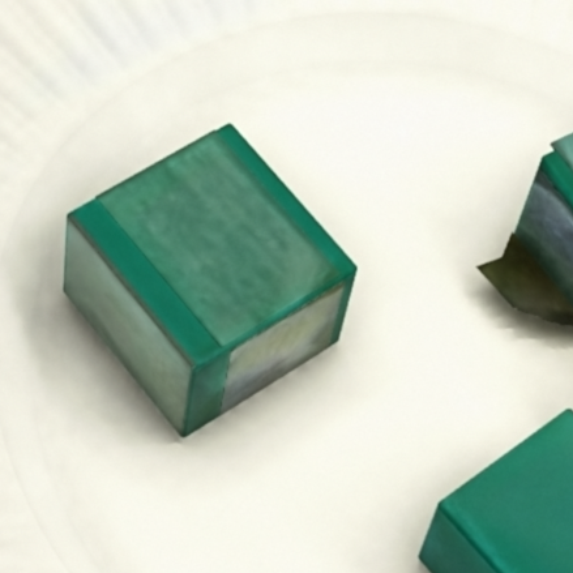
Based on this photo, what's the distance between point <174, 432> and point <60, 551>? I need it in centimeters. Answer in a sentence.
A straight line from point <174, 432> to point <60, 551> would be 3.7 centimeters long.

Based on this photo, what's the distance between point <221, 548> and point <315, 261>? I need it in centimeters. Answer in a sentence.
A straight line from point <221, 548> to point <315, 261> would be 5.4 centimeters long.

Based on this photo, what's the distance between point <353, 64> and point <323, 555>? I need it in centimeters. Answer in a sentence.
A straight line from point <353, 64> to point <323, 555> would be 10.9 centimeters long.

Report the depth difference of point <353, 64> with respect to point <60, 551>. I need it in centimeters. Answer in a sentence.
Point <353, 64> is farther from the camera than point <60, 551> by 7.2 centimeters.

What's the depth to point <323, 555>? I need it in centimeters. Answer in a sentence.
The camera's distance to point <323, 555> comes out to 39.3 centimeters.

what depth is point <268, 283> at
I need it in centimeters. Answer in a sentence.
Relative to the camera, point <268, 283> sits at a depth of 38.9 centimeters.

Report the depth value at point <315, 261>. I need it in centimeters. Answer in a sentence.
From where the picture was taken, point <315, 261> is about 39.2 centimeters away.

